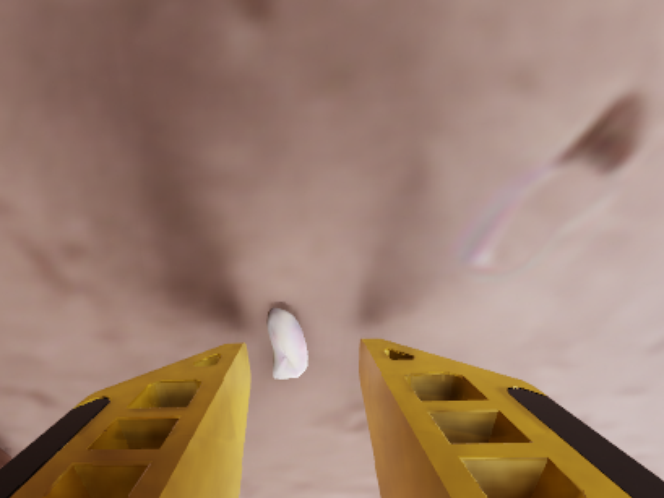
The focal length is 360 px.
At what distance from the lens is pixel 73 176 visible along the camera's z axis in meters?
0.076

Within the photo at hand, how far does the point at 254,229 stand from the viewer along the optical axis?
8.6cm

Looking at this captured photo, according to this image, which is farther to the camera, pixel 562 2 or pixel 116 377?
pixel 116 377

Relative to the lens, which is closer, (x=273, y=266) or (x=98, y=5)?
(x=98, y=5)

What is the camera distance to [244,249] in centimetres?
8.9

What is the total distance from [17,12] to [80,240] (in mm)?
50

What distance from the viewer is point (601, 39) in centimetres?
7.5

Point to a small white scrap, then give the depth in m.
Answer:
(286, 357), 0.100 m

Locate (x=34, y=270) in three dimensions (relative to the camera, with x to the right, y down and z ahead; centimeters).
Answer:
(-8.1, 0.6, 8.6)

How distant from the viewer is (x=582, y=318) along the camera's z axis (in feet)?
0.355

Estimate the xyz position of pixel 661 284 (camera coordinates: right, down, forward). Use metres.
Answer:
(0.082, 0.009, 0.104)

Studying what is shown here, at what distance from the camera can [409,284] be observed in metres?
0.098

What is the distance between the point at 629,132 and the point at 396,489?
0.086 m

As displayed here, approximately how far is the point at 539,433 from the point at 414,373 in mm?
22

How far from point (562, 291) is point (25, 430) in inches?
7.08

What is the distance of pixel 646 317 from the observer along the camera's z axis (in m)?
0.110

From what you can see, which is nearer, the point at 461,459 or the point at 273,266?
the point at 461,459

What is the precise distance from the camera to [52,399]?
109 mm
